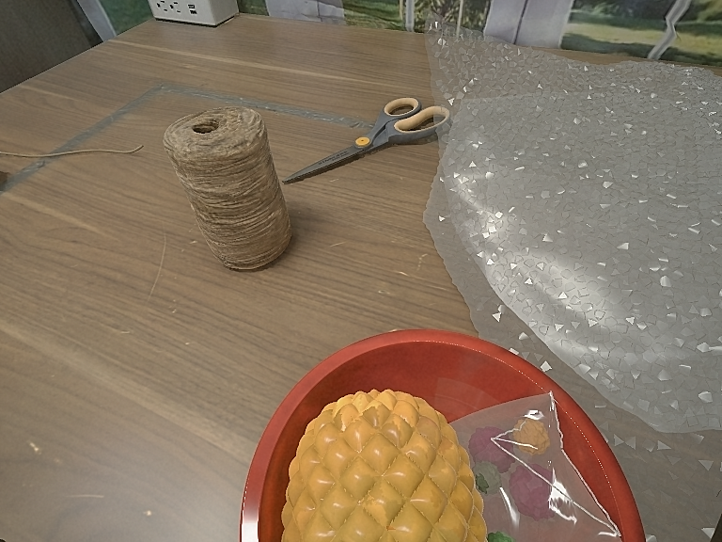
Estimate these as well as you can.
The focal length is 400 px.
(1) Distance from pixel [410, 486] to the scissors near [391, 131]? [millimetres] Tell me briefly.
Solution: Estimated: 362 millimeters.
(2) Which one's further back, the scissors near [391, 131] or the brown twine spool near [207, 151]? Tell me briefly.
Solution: the scissors
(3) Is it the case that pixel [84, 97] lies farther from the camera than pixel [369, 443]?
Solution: Yes
